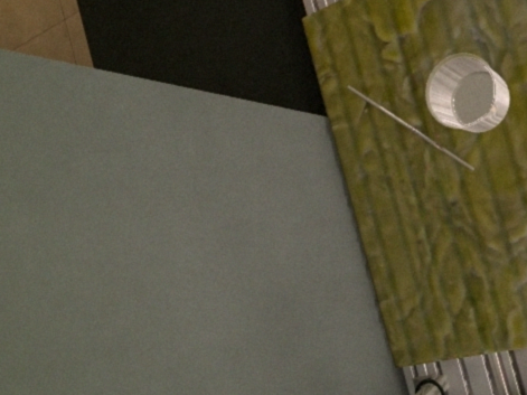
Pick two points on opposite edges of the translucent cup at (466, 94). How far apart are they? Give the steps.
Actual size ≈ 9.3 cm
Edge pixels: (439, 122), (492, 69)
Size in pixels = √((492 − 439)² + (122 − 69)²) = 75 px
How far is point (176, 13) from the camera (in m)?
1.179
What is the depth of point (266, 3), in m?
1.092
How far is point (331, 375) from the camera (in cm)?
81.0
